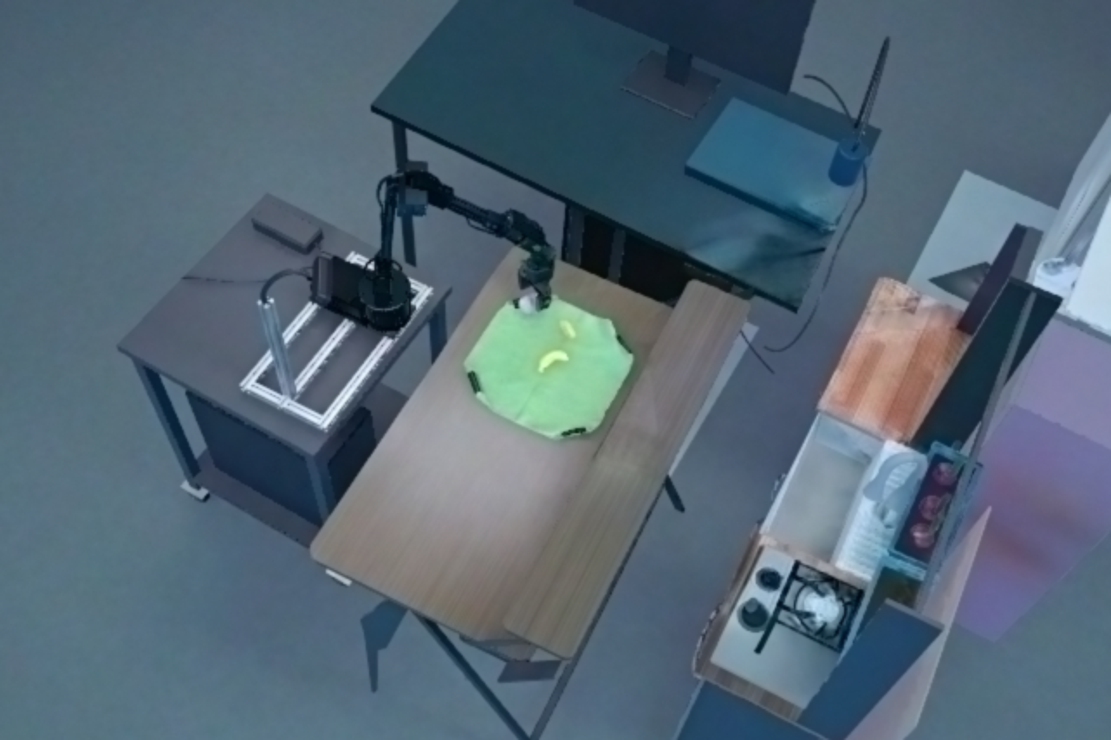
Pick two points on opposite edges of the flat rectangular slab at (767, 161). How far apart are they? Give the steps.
Actual size ≈ 36.1 cm
Opposite edges: (707, 133), (850, 199)
Size in the image = √((850 − 707)² + (199 − 133)²) = 157 px
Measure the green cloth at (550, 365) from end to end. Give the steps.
Actual size ≈ 28.7 cm
Opposite edges: (483, 332), (613, 396)
Size in the image = √((613 − 483)² + (396 − 332)²) = 145 px
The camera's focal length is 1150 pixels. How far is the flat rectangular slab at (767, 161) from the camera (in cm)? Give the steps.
Depth = focal length × actual size ÷ size in the image = 1150 × 36.1 ÷ 157 = 264.4 cm
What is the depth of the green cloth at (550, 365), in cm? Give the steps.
Depth = focal length × actual size ÷ size in the image = 1150 × 28.7 ÷ 145 = 227.6 cm
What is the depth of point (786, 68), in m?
2.553
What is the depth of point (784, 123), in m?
2.704
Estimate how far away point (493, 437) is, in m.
2.130
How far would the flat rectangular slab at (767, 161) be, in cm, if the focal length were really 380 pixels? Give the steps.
Depth = focal length × actual size ÷ size in the image = 380 × 36.1 ÷ 157 = 87.4 cm
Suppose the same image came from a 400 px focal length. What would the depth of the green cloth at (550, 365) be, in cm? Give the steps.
Depth = focal length × actual size ÷ size in the image = 400 × 28.7 ÷ 145 = 79.2 cm
